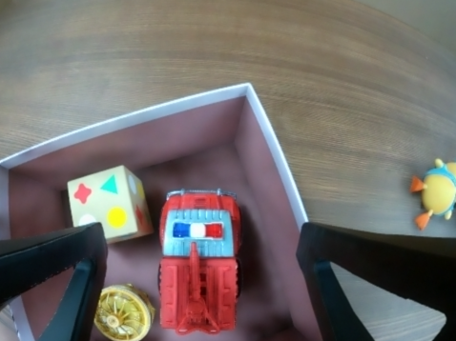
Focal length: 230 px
Question: Which of the red toy fire truck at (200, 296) and the cream toy cube is closer to the fingertips of the robot arm? Use a full sentence.
Answer: When the red toy fire truck and the cream toy cube are compared by distance to the fingertips, the closer is the red toy fire truck.

Question: Which of point (440, 156) and the yellow round toy at (117, 321) is closer to the fingertips of the robot arm? Use a full sentence.
Answer: When point (440, 156) and the yellow round toy at (117, 321) are compared by distance to the fingertips, the closer is the yellow round toy at (117, 321).

Question: Which of point (225, 277) and point (162, 10) is closer to the fingertips of the robot arm? Use a full sentence.
Answer: When point (225, 277) and point (162, 10) are compared by distance to the fingertips, the closer is point (225, 277).

